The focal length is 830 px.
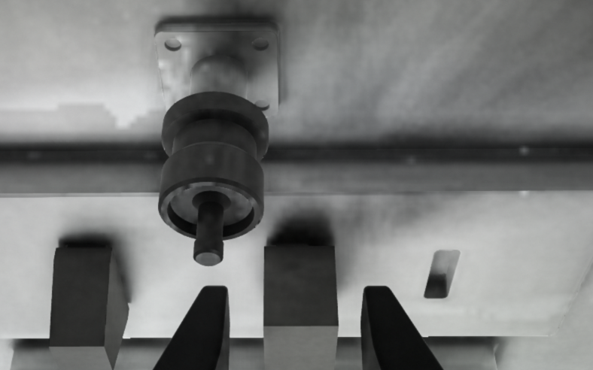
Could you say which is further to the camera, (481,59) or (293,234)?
(293,234)

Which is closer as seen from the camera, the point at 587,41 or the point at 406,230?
the point at 587,41

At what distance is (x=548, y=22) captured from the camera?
11.8 cm

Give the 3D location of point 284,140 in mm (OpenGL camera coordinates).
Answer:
(-2, 7, -137)

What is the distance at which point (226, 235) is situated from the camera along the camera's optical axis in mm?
111

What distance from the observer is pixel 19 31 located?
118mm

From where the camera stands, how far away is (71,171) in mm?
137

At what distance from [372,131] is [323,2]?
28mm

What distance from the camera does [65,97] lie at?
12.8 cm

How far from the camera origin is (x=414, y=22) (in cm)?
11.8

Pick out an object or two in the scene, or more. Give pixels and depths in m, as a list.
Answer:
- grey rectangular peg [289, 342]: 0.140 m
- dark grey stepped cylinder [226, 152]: 0.105 m

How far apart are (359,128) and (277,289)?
1.19 inches

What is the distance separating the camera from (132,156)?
0.14 meters

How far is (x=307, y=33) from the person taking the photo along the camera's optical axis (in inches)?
4.68

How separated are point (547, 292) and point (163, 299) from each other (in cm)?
7.4

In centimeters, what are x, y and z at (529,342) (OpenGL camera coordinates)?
(5.4, -3.6, -19.3)

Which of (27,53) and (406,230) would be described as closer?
(27,53)

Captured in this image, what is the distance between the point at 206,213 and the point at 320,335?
0.139ft
